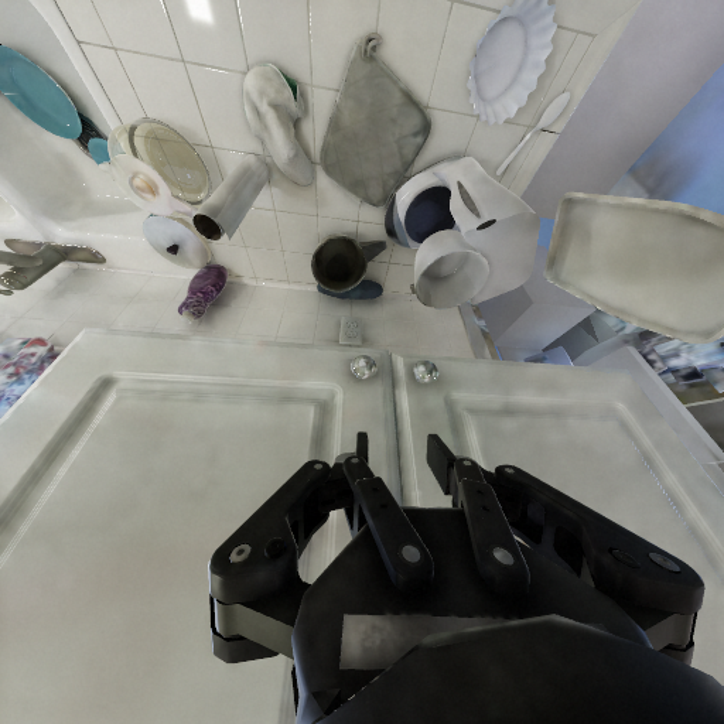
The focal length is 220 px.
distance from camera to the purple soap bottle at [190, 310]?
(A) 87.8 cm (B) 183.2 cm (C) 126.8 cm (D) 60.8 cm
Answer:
D
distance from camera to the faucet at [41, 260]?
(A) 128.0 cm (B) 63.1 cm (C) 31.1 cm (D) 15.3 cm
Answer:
B
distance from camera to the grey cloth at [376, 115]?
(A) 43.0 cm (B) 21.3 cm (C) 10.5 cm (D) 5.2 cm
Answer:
A
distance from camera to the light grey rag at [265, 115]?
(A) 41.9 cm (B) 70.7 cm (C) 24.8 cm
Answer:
A
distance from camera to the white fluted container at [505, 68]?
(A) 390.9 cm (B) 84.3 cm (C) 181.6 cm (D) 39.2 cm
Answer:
D
